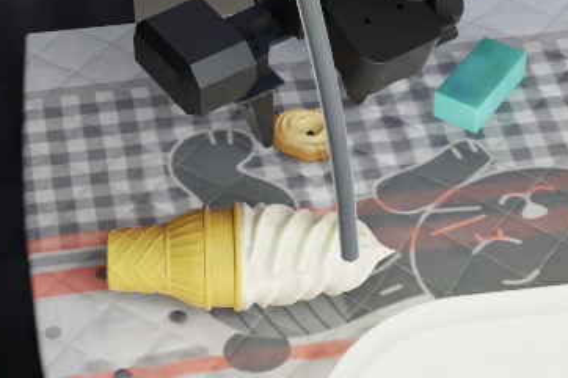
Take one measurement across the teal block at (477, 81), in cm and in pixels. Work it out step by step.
Physical size ≈ 3.3 cm
Endpoints: (458, 65), (502, 103)
Size in pixels = √((502 - 458)² + (103 - 65)²) = 58 px
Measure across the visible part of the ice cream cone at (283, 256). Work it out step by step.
Physical size ≈ 14.0 cm
Endpoints: (107, 256), (385, 256)
Size in pixels = 385 - 107 = 278 px
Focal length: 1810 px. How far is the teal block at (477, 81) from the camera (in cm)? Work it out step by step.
Depth = focal length × physical size / size in pixels = 1810 × 3.3 / 58 = 103.0 cm
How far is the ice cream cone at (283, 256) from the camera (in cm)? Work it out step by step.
Depth = focal length × physical size / size in pixels = 1810 × 14.0 / 278 = 91.2 cm
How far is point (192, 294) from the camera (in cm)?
89.3
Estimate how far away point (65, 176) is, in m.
0.998
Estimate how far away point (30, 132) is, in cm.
102.6
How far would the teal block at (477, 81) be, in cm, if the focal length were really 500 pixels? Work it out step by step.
Depth = focal length × physical size / size in pixels = 500 × 3.3 / 58 = 28.4 cm
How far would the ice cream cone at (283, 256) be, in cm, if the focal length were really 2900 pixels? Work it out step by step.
Depth = focal length × physical size / size in pixels = 2900 × 14.0 / 278 = 146.0 cm
